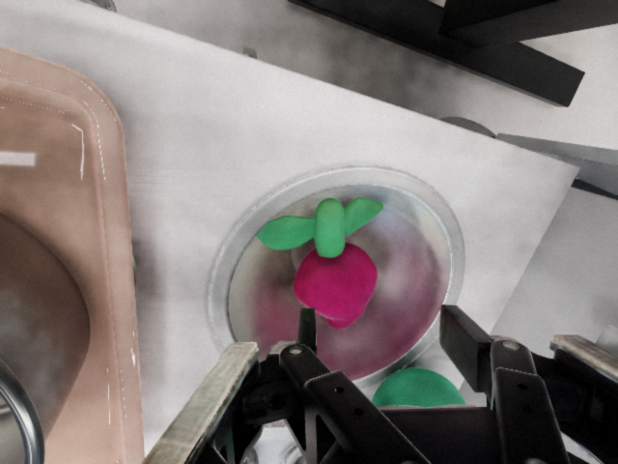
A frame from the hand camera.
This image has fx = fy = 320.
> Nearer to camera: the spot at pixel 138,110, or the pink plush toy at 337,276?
It's the spot at pixel 138,110.
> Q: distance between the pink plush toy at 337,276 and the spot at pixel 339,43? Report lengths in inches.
Close to 19.0in.
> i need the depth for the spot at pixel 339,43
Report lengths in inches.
21.5in from the camera.
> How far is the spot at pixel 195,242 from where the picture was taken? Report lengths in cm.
16.5cm or so.
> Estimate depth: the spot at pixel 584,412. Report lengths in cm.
10.5cm or so.
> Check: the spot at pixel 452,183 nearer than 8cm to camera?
No.
